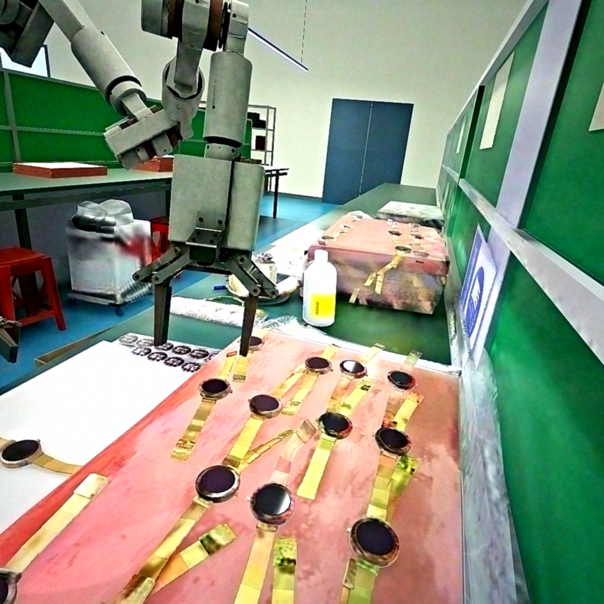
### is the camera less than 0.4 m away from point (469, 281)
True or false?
false

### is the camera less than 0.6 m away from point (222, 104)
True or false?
true

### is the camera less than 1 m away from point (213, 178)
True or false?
true

